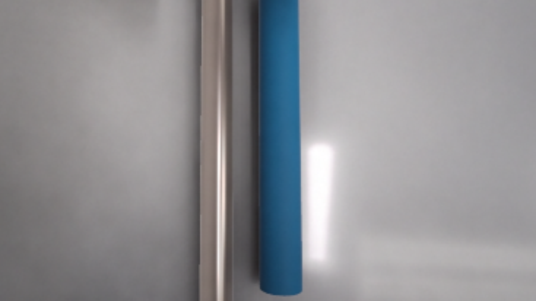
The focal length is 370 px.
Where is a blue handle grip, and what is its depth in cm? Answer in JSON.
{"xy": [285, 138], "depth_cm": 10.3}
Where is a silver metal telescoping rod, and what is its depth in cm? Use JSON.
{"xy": [218, 43], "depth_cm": 10.9}
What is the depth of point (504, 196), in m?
0.115
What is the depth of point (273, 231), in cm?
10.2
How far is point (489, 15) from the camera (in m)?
0.120
